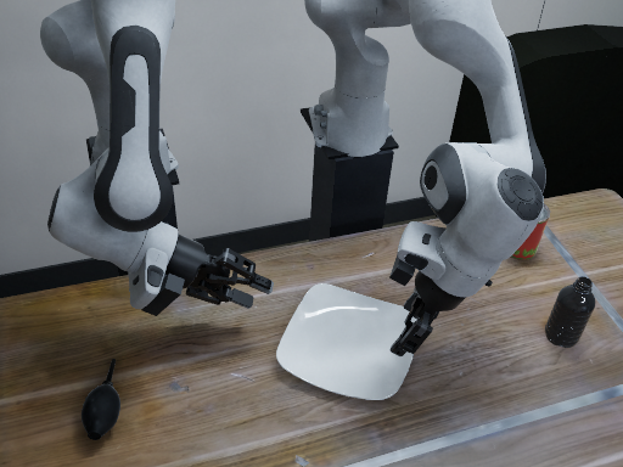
### At what distance from the camera does the plastic bottle seen at (557, 326) appear?
1152 millimeters.

### Compute the depth of the white plate seen at (337, 320) in camera coordinates.
1196 millimeters.

### camera to pixel (548, 133) distance pls
2437 millimeters.

### depth from camera for pixel (487, 141)
2369 millimeters.

### What's the depth of pixel (348, 41) in this frame?
1387 millimeters.

### Estimate depth: pixel (62, 445).
1006 millimeters.

### camera to pixel (432, 23) distance pls
939 millimeters.

